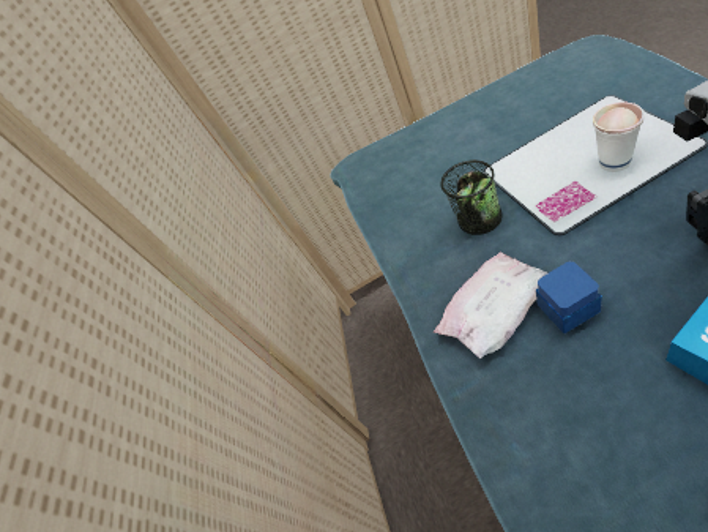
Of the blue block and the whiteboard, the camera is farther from the whiteboard.
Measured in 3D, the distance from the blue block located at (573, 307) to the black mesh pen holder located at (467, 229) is 10.4 in.
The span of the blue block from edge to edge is 3.1 in.
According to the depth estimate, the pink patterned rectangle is 29.2 in from the camera.
